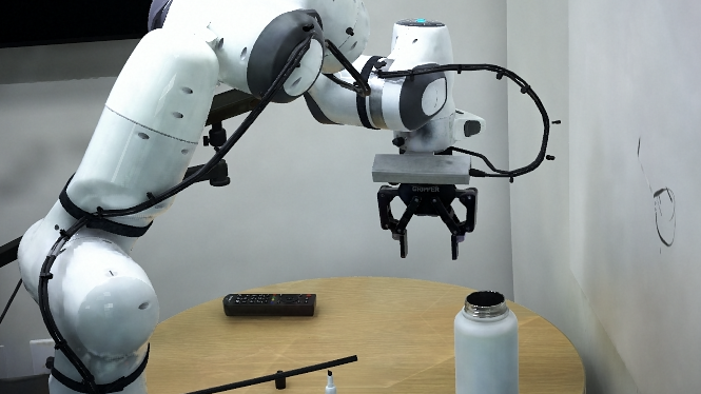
### Which object has the greater depth, point (11, 327) or the black remote control located at (288, 301)?
Point (11, 327).

### please estimate depth for the white water bottle located at (486, 311)
About 2.38 meters.

### Camera-to-point (143, 61) range?
About 1.84 meters.

